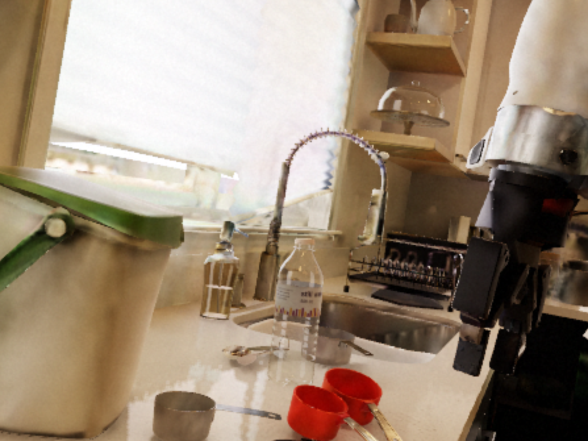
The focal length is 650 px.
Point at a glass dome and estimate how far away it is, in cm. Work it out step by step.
Position in the image: (424, 98)
Opposite edges: (385, 93), (441, 101)
Size in the image = sqrt((441 - 385)^2 + (101 - 93)^2) = 57 px
True size: about 20.7 cm
Depth = focal length * true size / size in the image = 650 * 20.7 / 57 = 236.1 cm
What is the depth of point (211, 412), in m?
0.640
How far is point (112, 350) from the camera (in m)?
0.599
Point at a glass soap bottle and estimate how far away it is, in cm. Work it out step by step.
Position in the image: (216, 266)
Opposite edges: (210, 319), (232, 222)
Size in the image = sqrt((232 - 210)^2 + (319 - 222)^2) = 99 px
True size: about 18.9 cm
Depth = focal length * true size / size in the image = 650 * 18.9 / 99 = 124.1 cm
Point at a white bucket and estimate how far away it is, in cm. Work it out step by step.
Position in the image: (38, 267)
Opposite edges: (40, 435), (71, 175)
Size in the image = sqrt((71 - 40)^2 + (435 - 175)^2) = 262 px
True size: about 24.0 cm
Depth = focal length * true size / size in the image = 650 * 24.0 / 262 = 59.5 cm
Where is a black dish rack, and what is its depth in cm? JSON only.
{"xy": [425, 261], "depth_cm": 224.4}
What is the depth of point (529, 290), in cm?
55.0
